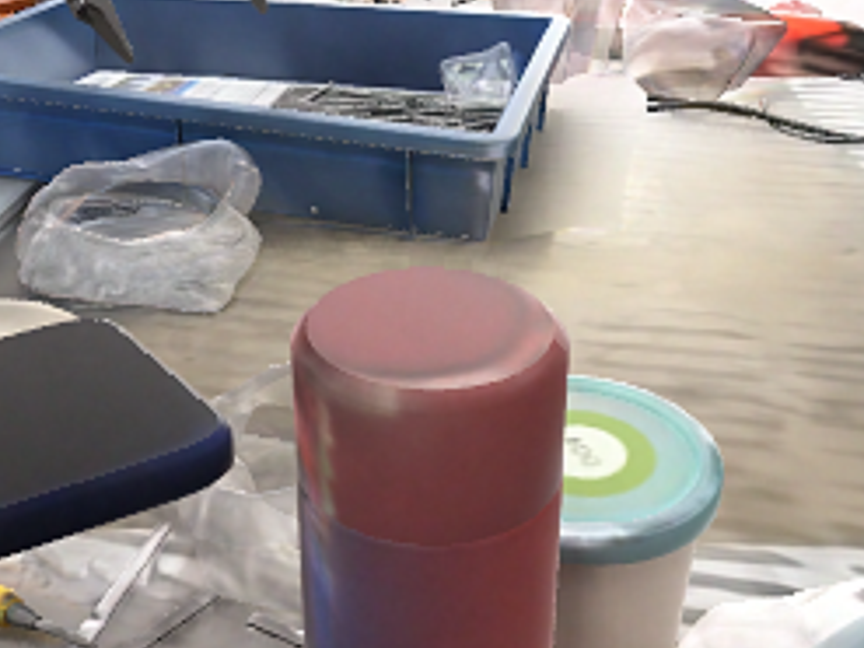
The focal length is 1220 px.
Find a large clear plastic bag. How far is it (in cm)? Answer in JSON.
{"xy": [131, 250], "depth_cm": 68.1}
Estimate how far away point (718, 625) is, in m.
0.411
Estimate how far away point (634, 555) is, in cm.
33.5
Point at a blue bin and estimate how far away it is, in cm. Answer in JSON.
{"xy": [445, 180], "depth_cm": 73.7}
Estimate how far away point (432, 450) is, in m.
0.256
